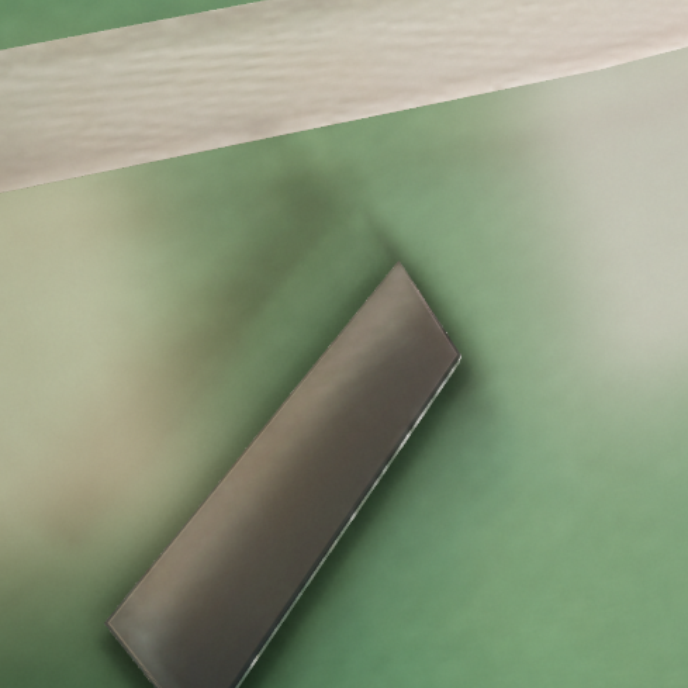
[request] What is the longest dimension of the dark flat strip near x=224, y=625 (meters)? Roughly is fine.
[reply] Approx. 0.12 metres.
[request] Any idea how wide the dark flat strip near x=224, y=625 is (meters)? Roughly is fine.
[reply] Approx. 0.03 metres.
